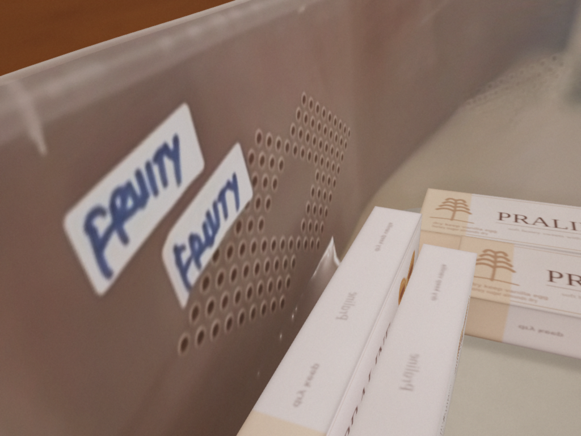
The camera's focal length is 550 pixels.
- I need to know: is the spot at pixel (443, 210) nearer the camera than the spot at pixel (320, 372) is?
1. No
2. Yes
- 1.
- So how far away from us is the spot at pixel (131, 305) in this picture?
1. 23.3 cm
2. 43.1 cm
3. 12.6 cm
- 3.
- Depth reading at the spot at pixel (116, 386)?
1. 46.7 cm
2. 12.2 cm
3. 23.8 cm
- 2.
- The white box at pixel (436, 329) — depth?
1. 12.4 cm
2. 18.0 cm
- 2.
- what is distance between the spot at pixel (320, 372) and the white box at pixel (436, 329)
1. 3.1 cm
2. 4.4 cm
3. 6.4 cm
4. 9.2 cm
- 2.
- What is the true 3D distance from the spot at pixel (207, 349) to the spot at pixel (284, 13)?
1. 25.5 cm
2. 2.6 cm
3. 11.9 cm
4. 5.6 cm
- 3.
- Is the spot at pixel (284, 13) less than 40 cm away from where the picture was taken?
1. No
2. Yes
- 2.
